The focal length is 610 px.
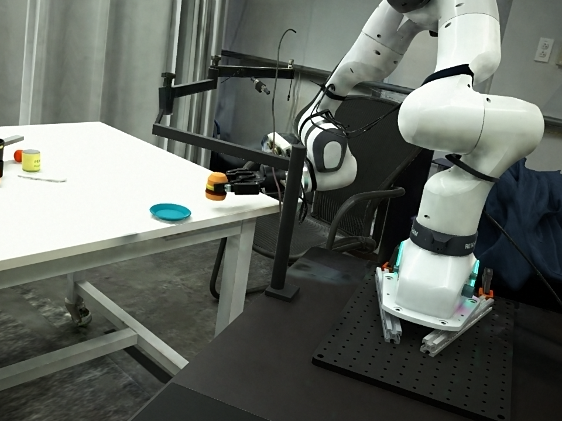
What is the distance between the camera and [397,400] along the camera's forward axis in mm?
932

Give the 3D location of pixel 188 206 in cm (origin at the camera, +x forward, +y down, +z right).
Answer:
(146.6, -0.9, -22.4)

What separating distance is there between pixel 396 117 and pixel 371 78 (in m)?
1.132

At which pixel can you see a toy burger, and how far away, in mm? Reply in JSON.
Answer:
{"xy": [211, 194], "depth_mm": 1439}

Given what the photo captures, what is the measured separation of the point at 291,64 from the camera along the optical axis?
1631 mm

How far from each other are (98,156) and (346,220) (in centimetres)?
119.2

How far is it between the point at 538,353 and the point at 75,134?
4.901 ft

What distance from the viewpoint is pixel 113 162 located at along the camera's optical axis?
172.1cm

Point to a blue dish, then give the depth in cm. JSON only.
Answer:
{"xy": [161, 211], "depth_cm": 139.8}

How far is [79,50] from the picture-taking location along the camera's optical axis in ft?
9.102

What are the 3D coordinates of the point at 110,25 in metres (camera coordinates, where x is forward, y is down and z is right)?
(2.923, -0.903, -0.828)

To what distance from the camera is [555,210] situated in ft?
4.637

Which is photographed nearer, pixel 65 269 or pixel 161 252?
pixel 65 269

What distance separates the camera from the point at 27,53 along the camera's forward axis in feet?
8.377

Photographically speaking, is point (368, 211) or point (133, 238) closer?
point (133, 238)

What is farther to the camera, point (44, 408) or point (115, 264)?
point (115, 264)

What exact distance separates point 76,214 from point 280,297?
1.614 feet

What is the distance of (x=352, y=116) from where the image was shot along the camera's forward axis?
2.625 meters

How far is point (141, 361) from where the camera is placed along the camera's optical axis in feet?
7.211
